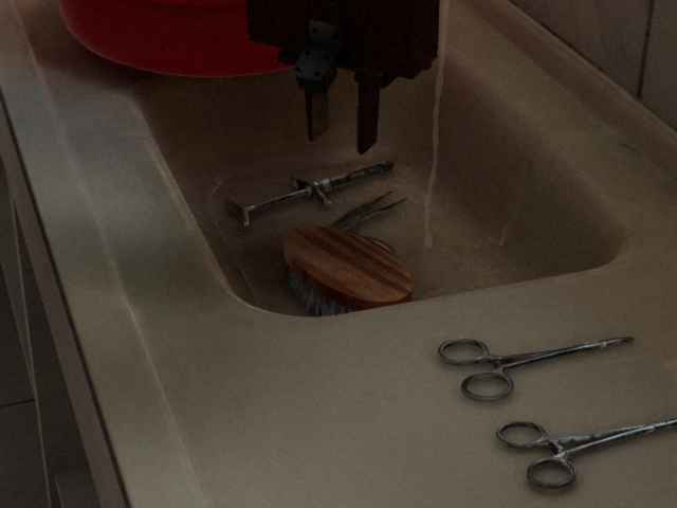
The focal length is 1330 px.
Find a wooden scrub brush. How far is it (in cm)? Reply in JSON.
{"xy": [362, 262], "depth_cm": 104.9}
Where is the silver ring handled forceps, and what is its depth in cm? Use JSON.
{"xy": [628, 432], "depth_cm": 76.5}
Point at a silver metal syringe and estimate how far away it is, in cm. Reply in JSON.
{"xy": [323, 186], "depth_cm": 121.4}
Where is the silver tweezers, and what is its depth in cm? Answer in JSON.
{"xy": [352, 215], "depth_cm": 117.7}
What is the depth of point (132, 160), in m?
1.061
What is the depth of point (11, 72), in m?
1.171
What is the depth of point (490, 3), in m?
1.326
